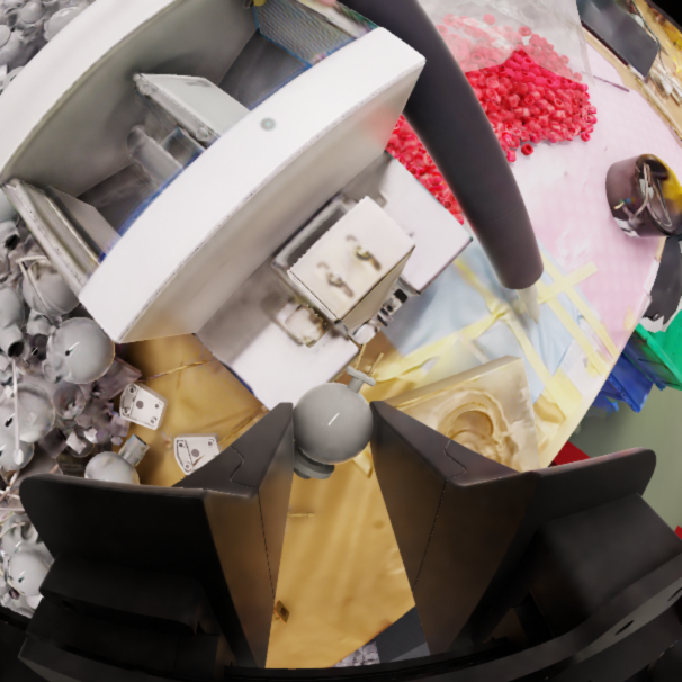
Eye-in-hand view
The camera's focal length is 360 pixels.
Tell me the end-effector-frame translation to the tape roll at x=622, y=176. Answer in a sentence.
In the gripper frame, the offset from the fingertips to the tape roll at x=622, y=176 is 0.260 m right, 0.131 m up and 0.130 m forward.
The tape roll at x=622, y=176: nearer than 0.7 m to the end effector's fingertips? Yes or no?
Yes
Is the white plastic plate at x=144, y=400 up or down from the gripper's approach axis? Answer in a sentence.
In the gripper's frame, pointing straight at the white plastic plate at x=144, y=400 requires the gripper to move down.
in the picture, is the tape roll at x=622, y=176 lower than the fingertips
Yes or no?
No.
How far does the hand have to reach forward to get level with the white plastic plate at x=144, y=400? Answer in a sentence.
Counting only the direction the gripper points, the white plastic plate at x=144, y=400 is ahead of the jaw tips by 0.106 m.
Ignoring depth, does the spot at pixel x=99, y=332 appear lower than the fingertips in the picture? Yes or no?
No.
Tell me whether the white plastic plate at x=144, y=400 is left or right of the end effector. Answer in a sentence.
To grasp the white plastic plate at x=144, y=400, the jaws have to slide left.
